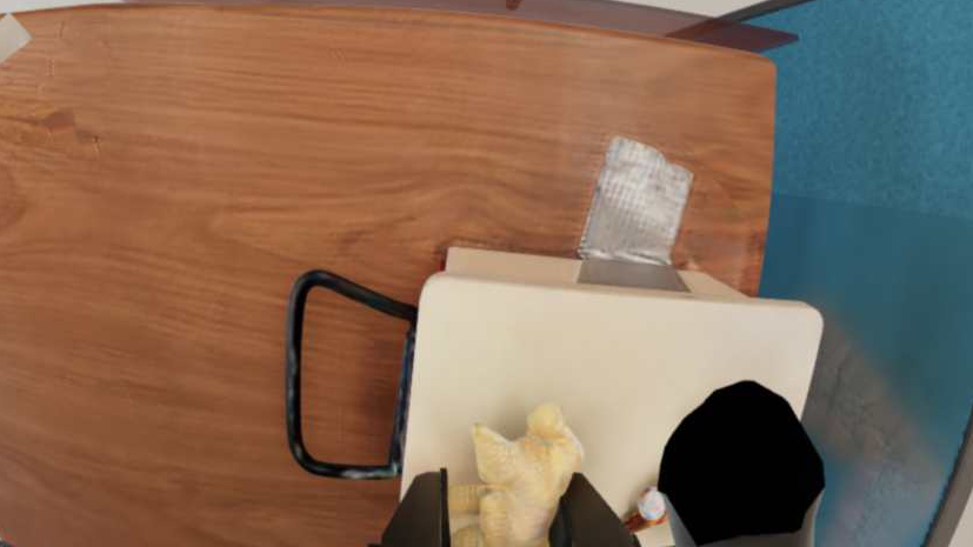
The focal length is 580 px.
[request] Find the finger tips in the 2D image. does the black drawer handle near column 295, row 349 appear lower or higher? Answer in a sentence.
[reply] The black drawer handle near column 295, row 349 is higher in the 2D image.
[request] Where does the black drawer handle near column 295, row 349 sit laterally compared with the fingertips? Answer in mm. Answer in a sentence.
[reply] That's 85 mm left.
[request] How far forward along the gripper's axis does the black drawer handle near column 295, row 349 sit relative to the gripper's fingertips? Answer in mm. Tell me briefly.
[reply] The black drawer handle near column 295, row 349: 72 mm.
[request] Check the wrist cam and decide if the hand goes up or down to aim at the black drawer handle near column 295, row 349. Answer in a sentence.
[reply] The gripper should go up.
